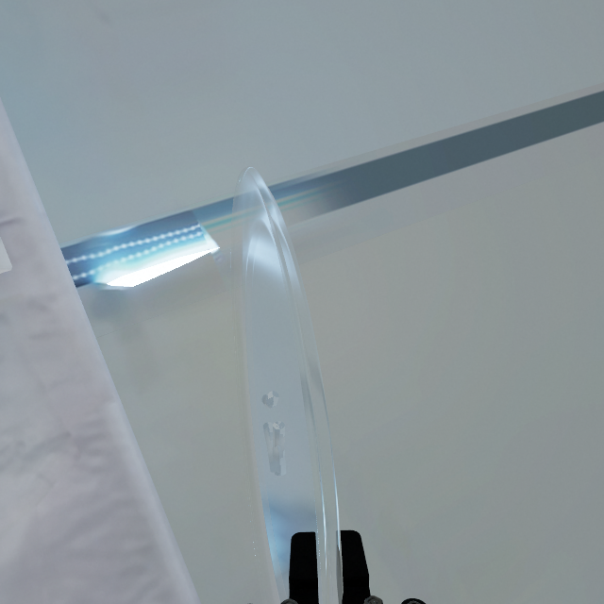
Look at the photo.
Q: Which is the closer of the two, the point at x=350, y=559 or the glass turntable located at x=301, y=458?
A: I'd say the point at x=350, y=559.
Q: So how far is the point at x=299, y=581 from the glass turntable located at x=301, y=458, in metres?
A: About 0.045 metres, straight-line.
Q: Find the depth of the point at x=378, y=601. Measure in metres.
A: Its depth is about 0.142 metres.
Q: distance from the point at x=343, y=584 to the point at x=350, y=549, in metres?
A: 0.011 metres
